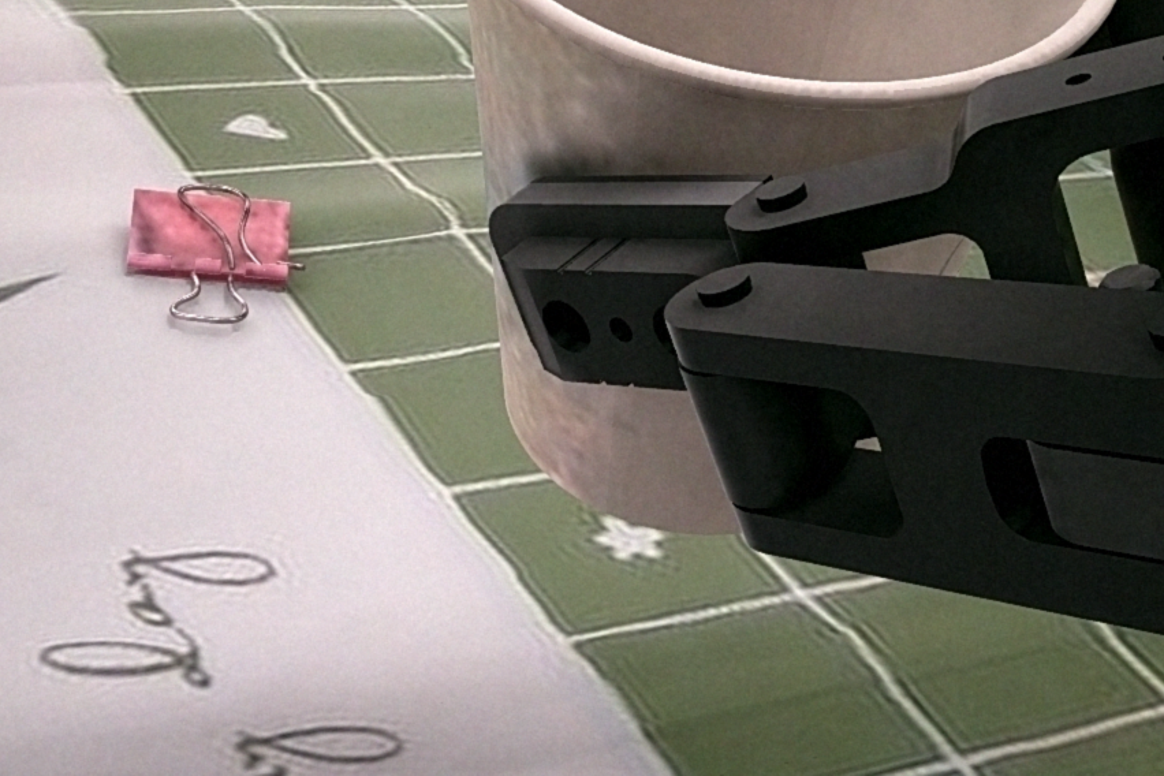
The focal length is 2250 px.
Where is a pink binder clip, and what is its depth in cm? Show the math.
Location: (237, 231)
Endpoints: (128, 254), (288, 254)
Span in pixels = 288 - 128 = 160 px
Physical span ≈ 3.4 cm
Distance from the camera = focal length * physical span / span in pixels = 2250 * 3.4 / 160 = 47.8 cm
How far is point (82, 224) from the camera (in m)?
0.49
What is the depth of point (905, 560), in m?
0.19
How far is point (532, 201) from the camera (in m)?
0.24
